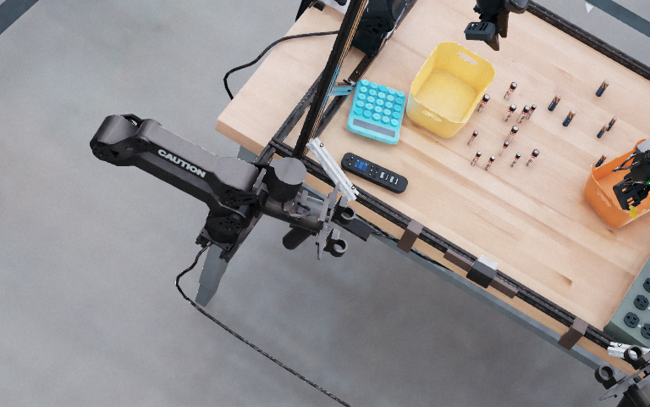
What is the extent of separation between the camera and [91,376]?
2963mm

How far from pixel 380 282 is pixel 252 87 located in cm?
97.9

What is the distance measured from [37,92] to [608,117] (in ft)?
5.29

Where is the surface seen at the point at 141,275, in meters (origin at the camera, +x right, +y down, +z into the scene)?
(-0.482, 0.188, 3.151)

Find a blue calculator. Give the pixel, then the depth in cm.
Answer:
(377, 108), 252.3 cm

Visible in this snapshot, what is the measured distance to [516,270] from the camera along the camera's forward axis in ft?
7.90

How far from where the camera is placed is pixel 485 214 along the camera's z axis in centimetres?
246.7

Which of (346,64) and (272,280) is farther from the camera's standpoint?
(272,280)

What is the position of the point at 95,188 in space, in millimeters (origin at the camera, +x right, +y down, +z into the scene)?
(-626, -40, 3263)

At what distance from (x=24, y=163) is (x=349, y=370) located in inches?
41.03

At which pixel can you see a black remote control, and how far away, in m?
[366, 172], 2.429 m

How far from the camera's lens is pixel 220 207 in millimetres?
2140

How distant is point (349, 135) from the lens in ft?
8.18

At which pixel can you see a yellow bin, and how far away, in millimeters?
[455, 92], 2627 millimeters

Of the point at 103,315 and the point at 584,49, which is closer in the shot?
the point at 584,49

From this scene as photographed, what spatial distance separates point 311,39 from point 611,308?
85.6cm

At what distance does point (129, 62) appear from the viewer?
3530mm

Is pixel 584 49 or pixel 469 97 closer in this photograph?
pixel 469 97

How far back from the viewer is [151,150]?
2109mm

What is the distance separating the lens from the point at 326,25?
8.691ft
